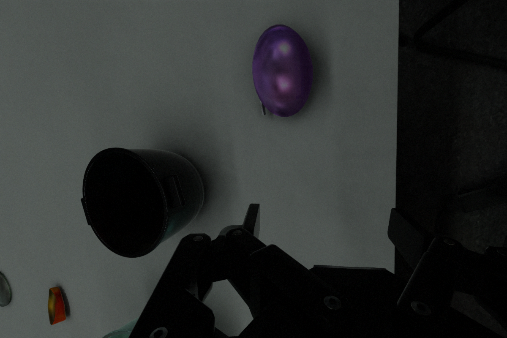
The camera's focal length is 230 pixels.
From the gripper's perspective, how far above or below its aim is the dark green pot near (139, 220) (millimetres)? Tell me briefly.
Roughly 74 mm down.
closest to fingertips? pixel (355, 75) / pixel (328, 156)
Answer in a sentence.
The answer is pixel (328, 156).
Tell me whether the jaws would still fall short of pixel (176, 192) once pushed 100 mm along their axis.
No
In the gripper's frame, what's the up/down move from the current aim to the purple fruit near (282, 87) (millimetres)? Answer in a sentence.
You need 90 mm up.
Sideways, where's the dark green pot near (139, 220) compared to the fingertips (millimetres)? Reply in plain English.
219 mm left to line up with the dark green pot near (139, 220).
